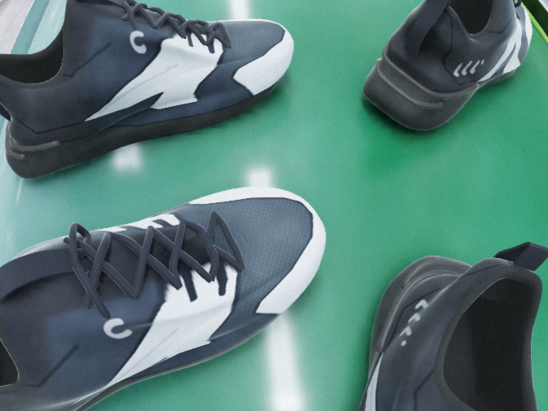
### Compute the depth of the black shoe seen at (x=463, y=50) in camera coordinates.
about 22.3 cm

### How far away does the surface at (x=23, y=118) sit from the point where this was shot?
about 20.9 cm

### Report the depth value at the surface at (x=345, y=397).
about 19.8 cm

